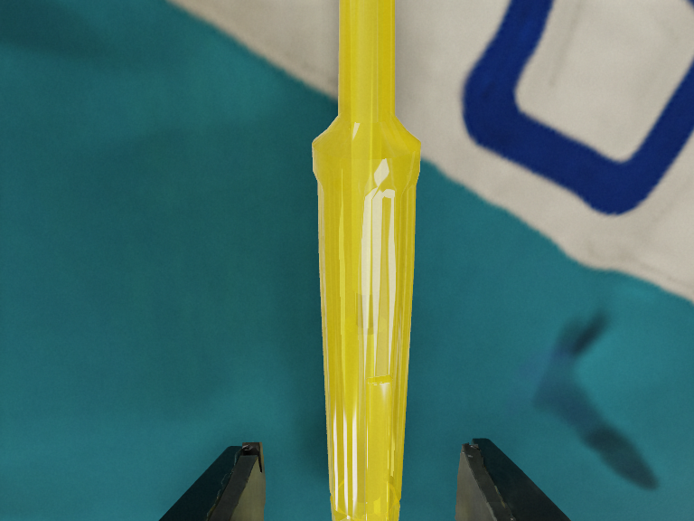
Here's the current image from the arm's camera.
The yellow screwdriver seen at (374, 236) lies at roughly 8.0 centimetres from the camera.
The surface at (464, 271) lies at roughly 10.8 centimetres from the camera.
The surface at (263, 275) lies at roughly 9.8 centimetres from the camera.
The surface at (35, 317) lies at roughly 9.1 centimetres from the camera.
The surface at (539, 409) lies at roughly 12.5 centimetres from the camera.
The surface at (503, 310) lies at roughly 11.3 centimetres from the camera.
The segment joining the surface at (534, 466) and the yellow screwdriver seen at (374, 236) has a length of 8.0 centimetres.
